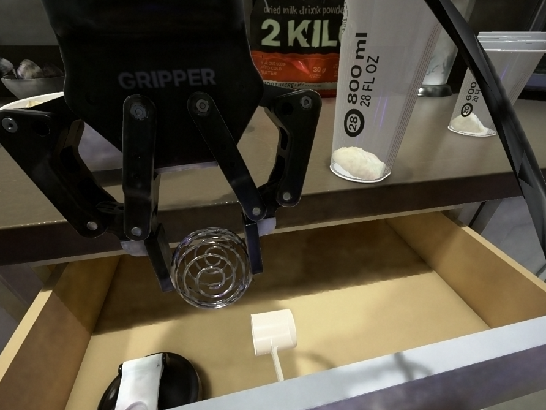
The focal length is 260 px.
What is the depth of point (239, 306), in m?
0.359
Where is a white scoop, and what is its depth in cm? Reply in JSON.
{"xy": [281, 336], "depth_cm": 28.3}
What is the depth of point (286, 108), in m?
0.124
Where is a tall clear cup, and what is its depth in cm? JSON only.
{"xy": [386, 72], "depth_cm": 21.5}
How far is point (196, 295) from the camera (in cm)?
37.4
